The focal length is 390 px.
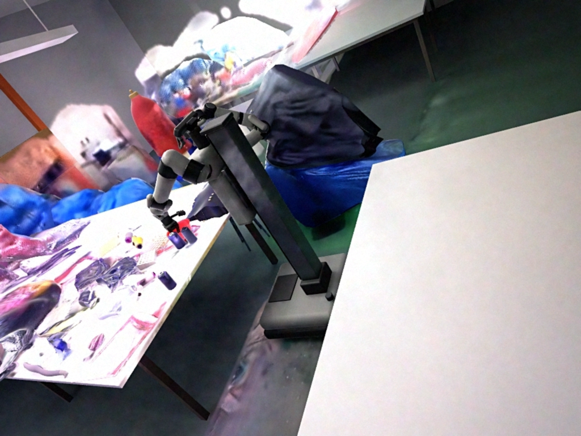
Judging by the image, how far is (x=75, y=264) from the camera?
267.2 centimetres

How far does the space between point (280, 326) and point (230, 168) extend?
0.904 meters

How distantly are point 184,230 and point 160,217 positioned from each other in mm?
186

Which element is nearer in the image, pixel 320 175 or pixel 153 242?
pixel 153 242

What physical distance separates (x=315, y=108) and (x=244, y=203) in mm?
1333

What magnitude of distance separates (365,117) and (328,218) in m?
0.864

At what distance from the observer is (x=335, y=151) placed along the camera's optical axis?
2.838m

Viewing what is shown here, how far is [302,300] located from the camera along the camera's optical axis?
6.905 ft

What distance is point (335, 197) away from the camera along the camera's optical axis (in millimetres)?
2871

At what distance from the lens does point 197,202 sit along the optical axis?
2359 mm

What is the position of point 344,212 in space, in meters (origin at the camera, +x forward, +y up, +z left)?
(2.929, 0.045, -0.407)

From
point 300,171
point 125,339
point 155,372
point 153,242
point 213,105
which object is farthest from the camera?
point 300,171

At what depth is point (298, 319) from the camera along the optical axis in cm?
202.4

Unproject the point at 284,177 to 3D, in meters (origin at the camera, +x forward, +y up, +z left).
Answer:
(2.818, 0.289, 0.043)

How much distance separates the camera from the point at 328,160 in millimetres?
2815

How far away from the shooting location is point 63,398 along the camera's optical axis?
8.828 feet

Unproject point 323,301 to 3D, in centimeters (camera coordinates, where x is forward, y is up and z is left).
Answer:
(202.0, -43.4, -17.2)

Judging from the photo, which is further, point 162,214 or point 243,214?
point 162,214

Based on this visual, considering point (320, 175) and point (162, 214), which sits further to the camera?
point (320, 175)

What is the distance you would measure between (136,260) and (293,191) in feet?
3.840

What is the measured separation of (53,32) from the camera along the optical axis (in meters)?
2.061

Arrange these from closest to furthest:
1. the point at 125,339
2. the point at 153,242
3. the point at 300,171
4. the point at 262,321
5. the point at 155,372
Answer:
1. the point at 125,339
2. the point at 155,372
3. the point at 262,321
4. the point at 153,242
5. the point at 300,171

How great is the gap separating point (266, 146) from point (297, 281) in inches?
49.43
